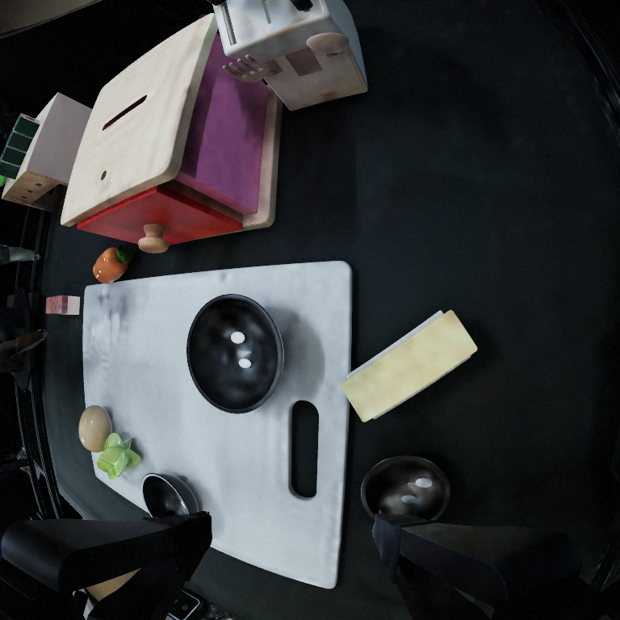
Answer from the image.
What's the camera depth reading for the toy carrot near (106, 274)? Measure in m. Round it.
0.29 m
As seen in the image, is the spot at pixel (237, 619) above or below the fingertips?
below
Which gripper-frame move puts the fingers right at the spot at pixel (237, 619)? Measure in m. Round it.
0.08 m to the left, 0.28 m down and 0.17 m forward
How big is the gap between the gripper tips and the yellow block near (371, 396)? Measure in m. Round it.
0.09 m
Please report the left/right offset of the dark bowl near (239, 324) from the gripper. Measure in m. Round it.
0.05 m to the left
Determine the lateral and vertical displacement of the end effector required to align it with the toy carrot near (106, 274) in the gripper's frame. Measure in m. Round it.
0.22 m to the left and 0.14 m up
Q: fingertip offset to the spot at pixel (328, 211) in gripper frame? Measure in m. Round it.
0.02 m to the right, 0.17 m up and 0.10 m forward
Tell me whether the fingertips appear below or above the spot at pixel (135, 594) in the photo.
above
